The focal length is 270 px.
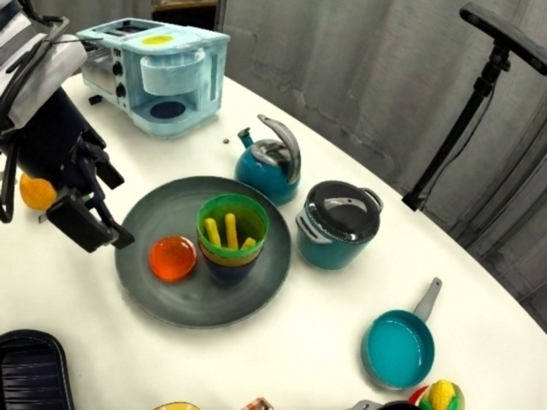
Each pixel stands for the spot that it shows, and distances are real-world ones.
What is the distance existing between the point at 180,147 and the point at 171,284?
307 millimetres

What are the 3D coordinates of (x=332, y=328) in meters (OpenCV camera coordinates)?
(0.081, 0.169, 0.338)

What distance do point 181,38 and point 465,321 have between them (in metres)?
0.736

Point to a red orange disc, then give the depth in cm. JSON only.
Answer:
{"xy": [172, 250], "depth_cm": 36.1}

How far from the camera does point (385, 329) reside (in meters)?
0.342

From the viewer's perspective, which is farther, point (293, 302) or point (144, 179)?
point (144, 179)

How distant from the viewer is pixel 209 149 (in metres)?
0.543

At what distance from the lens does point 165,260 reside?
0.349 meters

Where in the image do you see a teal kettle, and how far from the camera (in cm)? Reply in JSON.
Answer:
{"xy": [282, 184], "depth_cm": 44.0}

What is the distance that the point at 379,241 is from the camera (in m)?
0.452

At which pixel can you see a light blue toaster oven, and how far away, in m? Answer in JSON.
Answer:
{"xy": [172, 108], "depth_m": 0.554}

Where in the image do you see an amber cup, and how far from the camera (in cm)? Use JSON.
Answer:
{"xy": [249, 257], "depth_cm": 27.9}

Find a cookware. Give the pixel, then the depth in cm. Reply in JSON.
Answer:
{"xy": [339, 218], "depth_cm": 34.9}

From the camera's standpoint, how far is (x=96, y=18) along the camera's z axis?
3.907 ft

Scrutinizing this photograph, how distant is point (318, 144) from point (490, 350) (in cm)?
57.1

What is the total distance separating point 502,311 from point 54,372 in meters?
0.758

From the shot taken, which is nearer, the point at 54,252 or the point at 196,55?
the point at 54,252

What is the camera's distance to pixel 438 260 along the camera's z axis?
1.450ft

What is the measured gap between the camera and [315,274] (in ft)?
1.285

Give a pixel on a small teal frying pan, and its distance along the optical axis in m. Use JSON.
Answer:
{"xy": [386, 363], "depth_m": 0.307}

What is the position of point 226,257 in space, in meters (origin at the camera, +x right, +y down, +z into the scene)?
(-0.048, 0.053, 0.268)

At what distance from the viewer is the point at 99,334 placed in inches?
10.78

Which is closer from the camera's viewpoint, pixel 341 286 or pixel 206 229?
pixel 206 229
